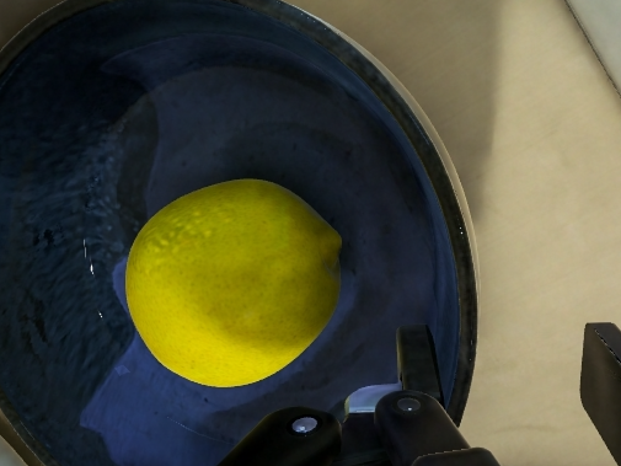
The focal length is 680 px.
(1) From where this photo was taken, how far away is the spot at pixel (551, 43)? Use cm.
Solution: 21.5 cm.
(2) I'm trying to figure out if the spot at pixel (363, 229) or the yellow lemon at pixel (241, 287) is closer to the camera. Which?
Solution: The yellow lemon at pixel (241, 287).
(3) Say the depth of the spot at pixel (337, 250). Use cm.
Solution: 22.5 cm.
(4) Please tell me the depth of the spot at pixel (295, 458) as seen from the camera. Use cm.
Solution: 10.7 cm.
